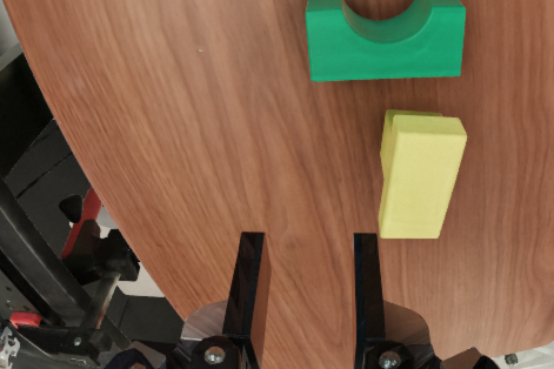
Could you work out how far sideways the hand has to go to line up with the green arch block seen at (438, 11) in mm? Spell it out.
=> right: forty-six millimetres
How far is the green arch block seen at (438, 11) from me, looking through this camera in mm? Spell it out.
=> one hundred fifty-three millimetres
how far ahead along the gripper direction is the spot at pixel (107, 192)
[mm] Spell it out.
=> ninety-three millimetres
